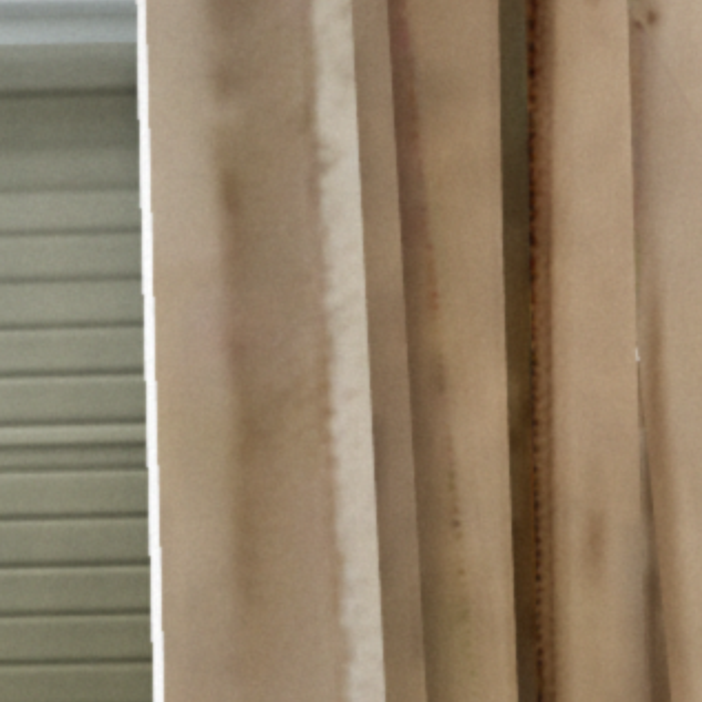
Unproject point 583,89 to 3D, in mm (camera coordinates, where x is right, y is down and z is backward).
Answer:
(39, -46, -158)

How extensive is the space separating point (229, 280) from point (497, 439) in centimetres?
6.7

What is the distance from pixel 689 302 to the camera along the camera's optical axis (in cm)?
15.9

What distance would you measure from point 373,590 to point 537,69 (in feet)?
0.369

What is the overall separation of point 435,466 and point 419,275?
0.104 feet

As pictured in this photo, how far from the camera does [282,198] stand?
85mm

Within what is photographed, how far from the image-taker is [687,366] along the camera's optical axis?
15.5 centimetres

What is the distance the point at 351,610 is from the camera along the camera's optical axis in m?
0.077

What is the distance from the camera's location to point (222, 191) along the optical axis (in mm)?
83

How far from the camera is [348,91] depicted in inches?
3.54

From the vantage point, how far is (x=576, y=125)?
157 millimetres

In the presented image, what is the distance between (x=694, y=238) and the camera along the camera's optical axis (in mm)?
162

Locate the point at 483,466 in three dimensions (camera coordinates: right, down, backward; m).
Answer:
(0.020, 0.021, -0.132)
